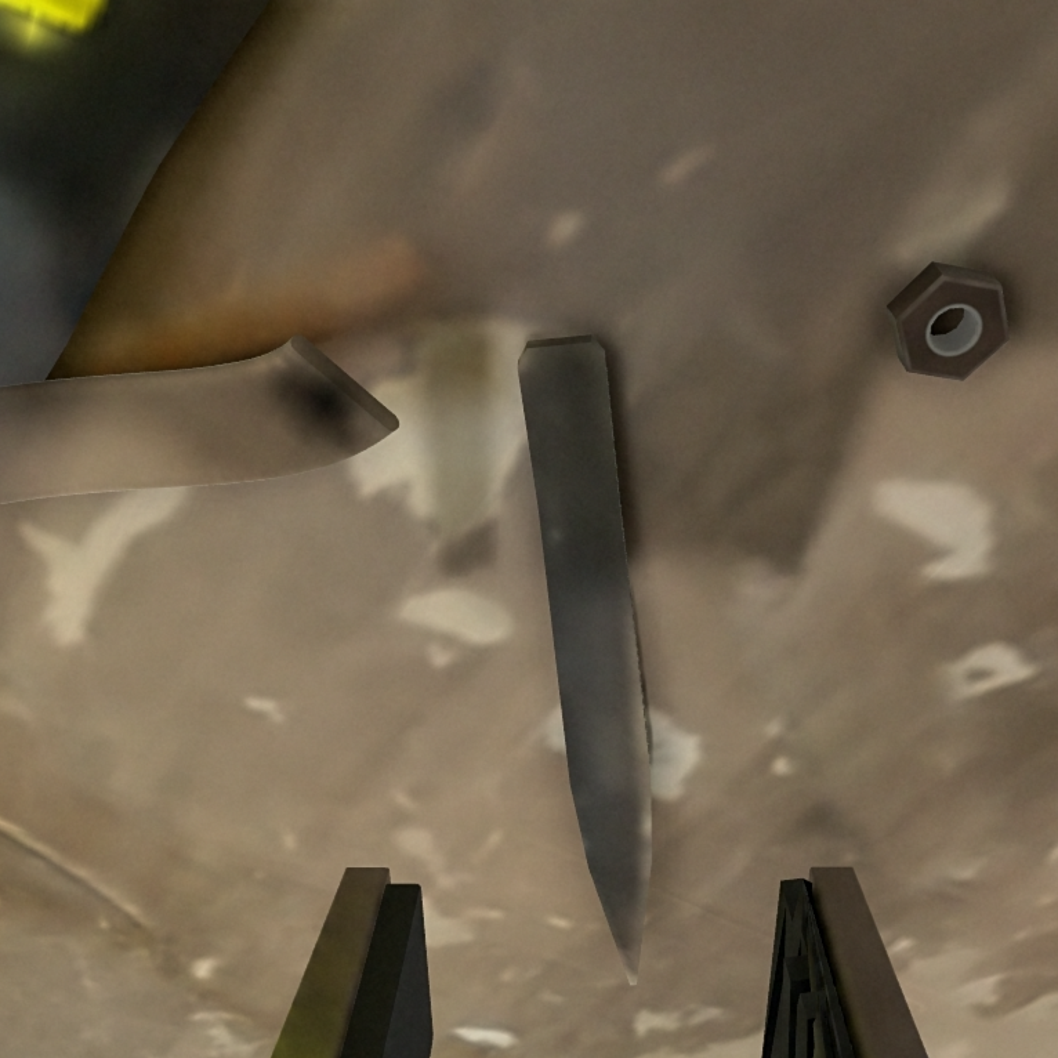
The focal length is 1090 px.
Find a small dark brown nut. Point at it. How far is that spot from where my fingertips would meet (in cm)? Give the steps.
Where the fingertips would meet: pixel (599, 958), depth: about 10.0 cm
Small dark brown nut: pixel (959, 286), depth: about 11.4 cm
Ahead = object depth - fingertip depth = 11.4 - 10.0 = 1.4 cm
Right of the fingertips: about 3.8 cm
Down from the fingertips: about -6.5 cm
Total distance = sqrt(ahead^2 + right^2 + down^2) = sqrt(1.4^2 + 3.8^2 + (-6.5)^2) = 7.7 cm
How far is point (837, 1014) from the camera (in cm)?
8.2
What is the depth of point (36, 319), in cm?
11.0
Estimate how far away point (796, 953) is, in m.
0.09
